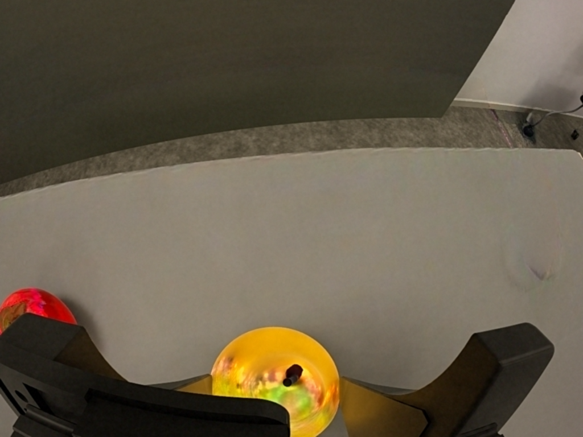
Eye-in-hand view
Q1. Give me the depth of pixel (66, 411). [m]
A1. 0.033 m

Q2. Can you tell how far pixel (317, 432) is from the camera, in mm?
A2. 124 mm

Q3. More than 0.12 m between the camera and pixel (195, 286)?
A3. yes

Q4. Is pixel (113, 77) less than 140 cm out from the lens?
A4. yes

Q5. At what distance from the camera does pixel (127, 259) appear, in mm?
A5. 233 mm

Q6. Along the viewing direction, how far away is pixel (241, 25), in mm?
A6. 751 mm

